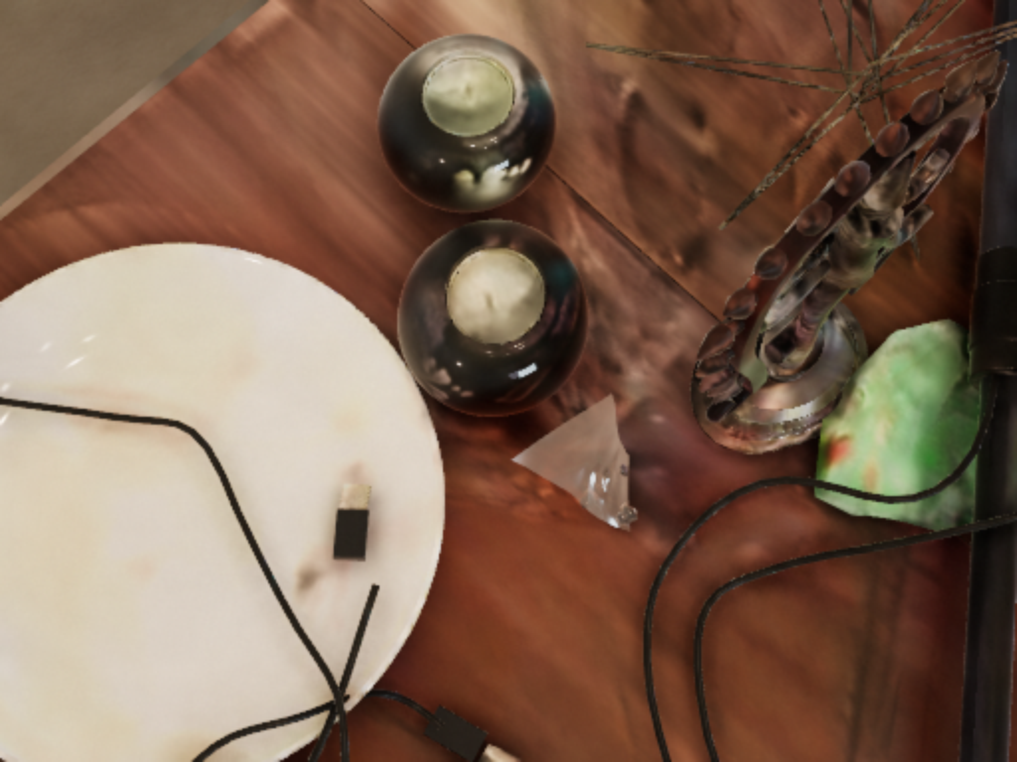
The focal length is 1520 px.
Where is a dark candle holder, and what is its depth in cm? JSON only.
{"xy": [505, 314], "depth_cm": 60.3}
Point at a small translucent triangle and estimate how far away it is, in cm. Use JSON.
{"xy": [567, 453], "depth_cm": 59.2}
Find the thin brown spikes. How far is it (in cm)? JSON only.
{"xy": [859, 96], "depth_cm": 58.4}
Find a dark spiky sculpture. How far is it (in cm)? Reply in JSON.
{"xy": [795, 374], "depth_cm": 62.1}
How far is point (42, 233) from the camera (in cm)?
66.3
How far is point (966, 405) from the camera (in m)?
0.649
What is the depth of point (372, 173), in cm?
67.9
